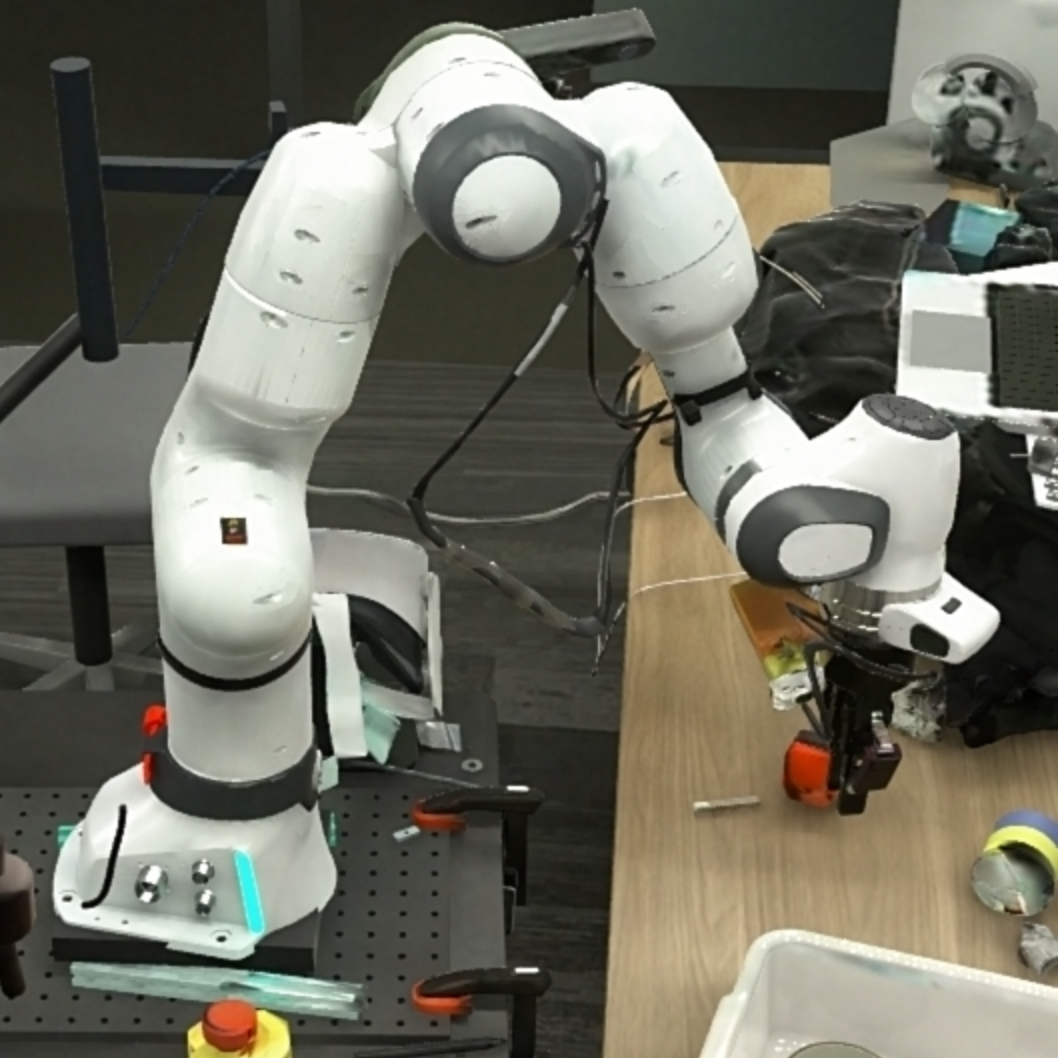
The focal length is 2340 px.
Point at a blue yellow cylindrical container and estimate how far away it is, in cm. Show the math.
Position in the image: (1023, 843)
Endpoints: (1014, 812), (1014, 916)
Span in the image = 916 - 812 = 104 px
Physical span ≈ 8.6 cm
Distance from the camera = focal length · physical span / span in the image = 2340 · 8.6 / 104 = 193.5 cm
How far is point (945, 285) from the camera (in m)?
2.669
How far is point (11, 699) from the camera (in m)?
2.169
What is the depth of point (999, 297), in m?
2.644
